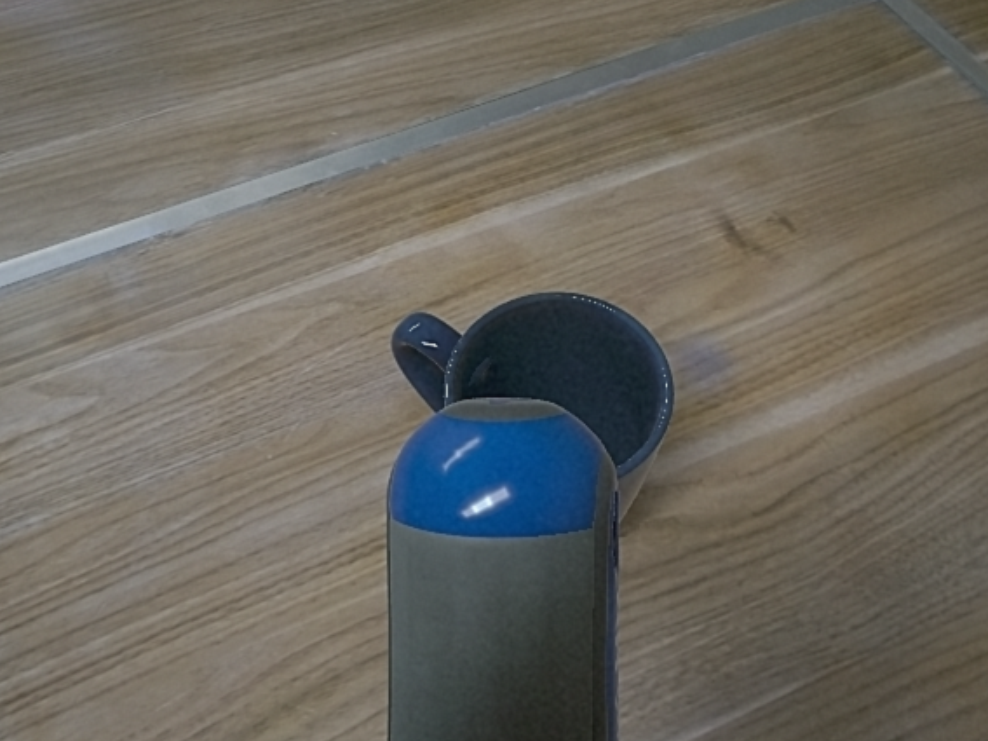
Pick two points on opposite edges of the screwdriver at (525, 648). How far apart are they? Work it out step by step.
True size ≈ 3.2 cm
Opposite edges: (388, 648), (618, 648)
Size in pixels = 618 - 388 = 230 px
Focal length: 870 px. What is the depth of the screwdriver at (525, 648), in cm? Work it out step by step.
Depth = focal length * true size / size in pixels = 870 * 3.2 / 230 = 12.1 cm
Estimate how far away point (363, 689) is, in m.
0.36
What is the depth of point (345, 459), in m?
0.42
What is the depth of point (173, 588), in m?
0.39
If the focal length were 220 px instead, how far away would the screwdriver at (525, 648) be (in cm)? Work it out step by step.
Depth = focal length * true size / size in pixels = 220 * 3.2 / 230 = 3.1 cm
